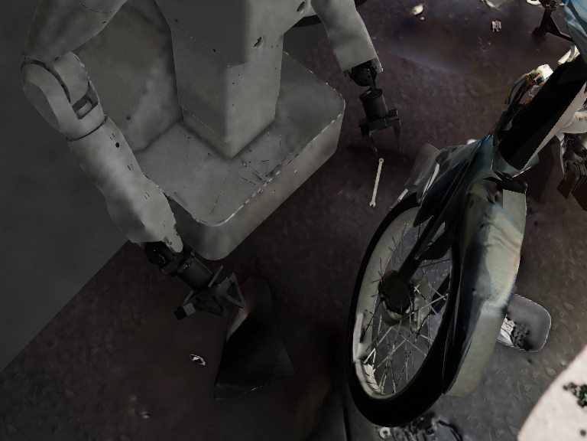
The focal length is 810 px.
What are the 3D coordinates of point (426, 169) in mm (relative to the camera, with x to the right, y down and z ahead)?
(292, -112, 1789)

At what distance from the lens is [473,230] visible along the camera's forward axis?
1432 millimetres

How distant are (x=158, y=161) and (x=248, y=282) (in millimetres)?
376

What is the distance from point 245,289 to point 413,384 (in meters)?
0.584

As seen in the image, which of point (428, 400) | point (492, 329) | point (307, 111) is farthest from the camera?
point (307, 111)

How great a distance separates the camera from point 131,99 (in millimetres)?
1810

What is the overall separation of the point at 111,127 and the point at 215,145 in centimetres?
34.4

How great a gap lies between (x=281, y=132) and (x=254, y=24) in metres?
0.539

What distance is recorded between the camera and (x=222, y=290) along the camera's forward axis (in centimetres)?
177.2

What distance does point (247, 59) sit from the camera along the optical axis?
151.7 centimetres

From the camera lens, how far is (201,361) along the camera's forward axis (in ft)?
6.345

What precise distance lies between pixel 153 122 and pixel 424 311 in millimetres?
749

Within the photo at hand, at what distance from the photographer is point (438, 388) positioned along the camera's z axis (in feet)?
5.040

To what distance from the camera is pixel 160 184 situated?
187.9 centimetres

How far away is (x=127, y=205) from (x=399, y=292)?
59.1cm

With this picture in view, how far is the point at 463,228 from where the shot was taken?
1.469 meters

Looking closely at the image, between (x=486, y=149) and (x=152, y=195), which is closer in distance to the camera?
(x=486, y=149)

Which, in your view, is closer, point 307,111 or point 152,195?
point 152,195

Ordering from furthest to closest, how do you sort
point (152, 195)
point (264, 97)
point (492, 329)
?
point (264, 97) > point (152, 195) > point (492, 329)

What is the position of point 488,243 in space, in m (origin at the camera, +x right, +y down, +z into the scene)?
(0.341, 0.041, 1.422)

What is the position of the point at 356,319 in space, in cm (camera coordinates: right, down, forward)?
(15.2, 23.8, 195.5)

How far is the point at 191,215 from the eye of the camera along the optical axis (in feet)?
6.061

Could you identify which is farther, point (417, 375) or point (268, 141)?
point (268, 141)
